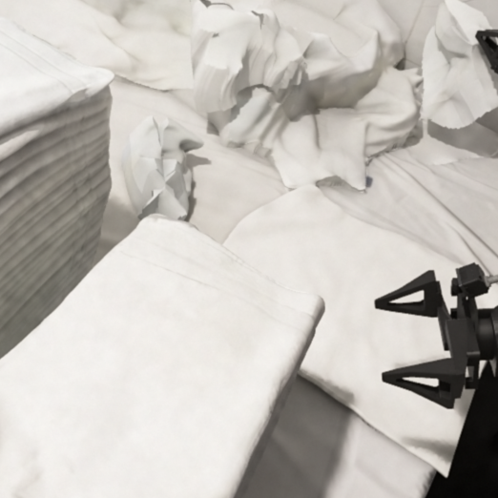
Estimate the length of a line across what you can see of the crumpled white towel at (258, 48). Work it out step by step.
Actual span ≈ 20.7 cm
Opposite edges: (190, 54), (298, 46)
Apparent span = √((298 - 190)² + (54 - 46)²) = 108 px
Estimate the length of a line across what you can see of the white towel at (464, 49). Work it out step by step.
Actual span ≈ 24.4 cm
Opposite edges: (464, 3), (464, 126)
Apparent span = 126 - 3 = 123 px
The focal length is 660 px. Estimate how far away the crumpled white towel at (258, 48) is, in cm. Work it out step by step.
Distance = focal length · actual span / apparent span = 660 · 20.7 / 108 = 126.5 cm
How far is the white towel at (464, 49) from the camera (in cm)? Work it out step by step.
Distance = focal length · actual span / apparent span = 660 · 24.4 / 123 = 130.9 cm
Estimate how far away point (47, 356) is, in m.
0.554
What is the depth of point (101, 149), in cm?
76.0
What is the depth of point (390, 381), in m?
0.718
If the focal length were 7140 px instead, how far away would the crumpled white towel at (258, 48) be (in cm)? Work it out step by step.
Distance = focal length · actual span / apparent span = 7140 · 20.7 / 108 = 1368.5 cm
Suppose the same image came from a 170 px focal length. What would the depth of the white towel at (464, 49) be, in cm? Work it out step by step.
Distance = focal length · actual span / apparent span = 170 · 24.4 / 123 = 33.7 cm
